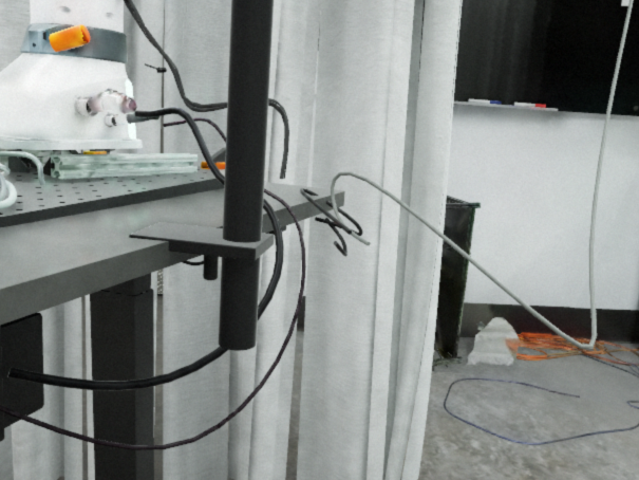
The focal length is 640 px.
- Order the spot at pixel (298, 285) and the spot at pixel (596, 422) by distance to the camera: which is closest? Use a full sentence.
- Between the spot at pixel (596, 422) and the spot at pixel (298, 285), the nearer to the camera turns out to be the spot at pixel (298, 285).
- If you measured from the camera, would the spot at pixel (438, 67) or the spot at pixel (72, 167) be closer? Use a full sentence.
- Between the spot at pixel (72, 167) and the spot at pixel (438, 67), the nearer to the camera turns out to be the spot at pixel (72, 167).
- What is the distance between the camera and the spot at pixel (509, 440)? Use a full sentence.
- The distance between the lens and the spot at pixel (509, 440) is 1.93 m.
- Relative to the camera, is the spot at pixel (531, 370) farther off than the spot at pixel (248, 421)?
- yes
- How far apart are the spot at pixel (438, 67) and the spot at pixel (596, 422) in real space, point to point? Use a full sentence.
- The spot at pixel (596, 422) lies at a distance from the spot at pixel (438, 67) of about 1.36 m.
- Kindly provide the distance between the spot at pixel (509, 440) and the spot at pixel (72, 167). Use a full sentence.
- The estimated distance from the spot at pixel (72, 167) to the spot at pixel (509, 440) is 1.63 m.
